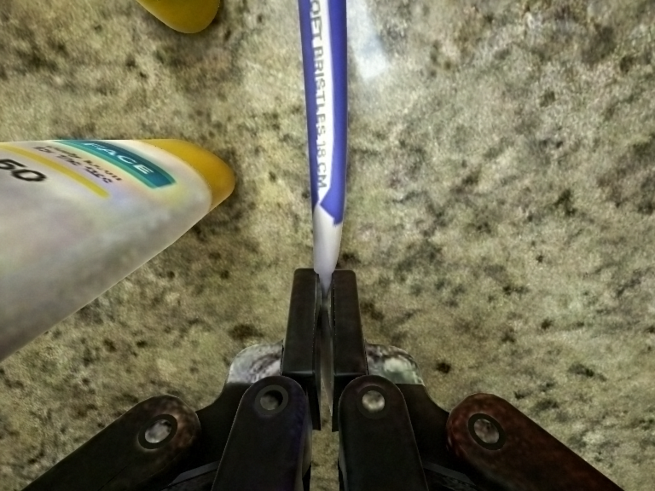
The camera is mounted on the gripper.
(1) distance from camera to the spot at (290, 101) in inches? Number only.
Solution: 5.2
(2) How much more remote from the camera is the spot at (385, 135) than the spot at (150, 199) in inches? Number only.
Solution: 2.1
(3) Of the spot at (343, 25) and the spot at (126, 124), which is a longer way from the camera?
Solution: spot at (126, 124)
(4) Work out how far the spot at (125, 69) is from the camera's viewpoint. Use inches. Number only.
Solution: 5.1
